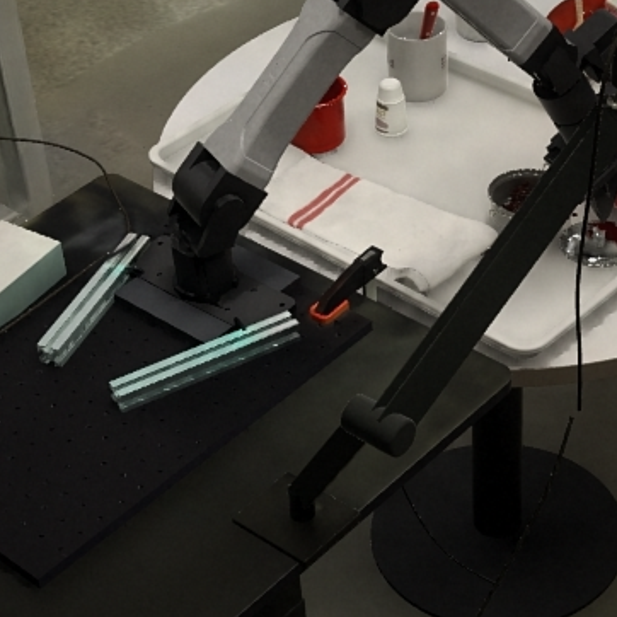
In this picture, how far from the camera is the container at (392, 111)? Answer in metres.
It's roughly 2.34 m from the lens.
For the log: distance between the surface at (467, 50) and the container at (392, 111)? Answer in metres.
Best guess: 0.25 m.
Please determine how far apart the surface at (455, 486) and the surface at (481, 236) are. Answer in metres.
About 0.80 m apart.
Depth reading at the surface at (455, 486)? Answer in metres.
About 2.86 m.
Measure the straight-line distance from the surface at (98, 392) to the surface at (394, 435). Answer in metres.
That's roughly 0.45 m.
If I'm looking through this camera, how far away is the surface at (116, 471)? Answer in metres.
Close to 1.67 m.
Give me the depth of the surface at (65, 553). Answer in metres.
About 1.60 m from the camera.
